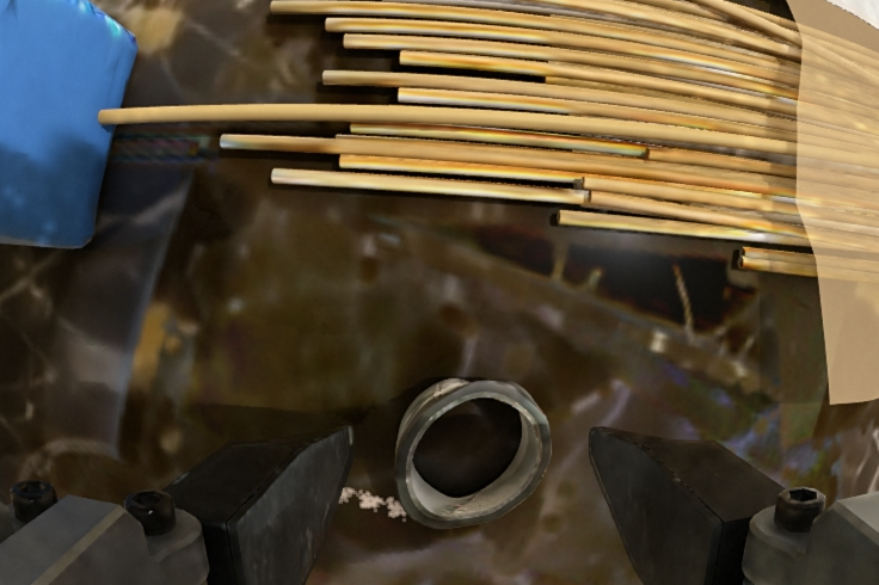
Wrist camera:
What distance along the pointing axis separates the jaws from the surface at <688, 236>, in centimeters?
Approximately 2.1 centimeters.
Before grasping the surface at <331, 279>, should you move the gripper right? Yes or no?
No
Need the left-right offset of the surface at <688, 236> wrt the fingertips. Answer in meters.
Around 0.056 meters right.
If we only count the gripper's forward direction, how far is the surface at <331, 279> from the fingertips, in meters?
Roughly 0.010 meters ahead of the tips.
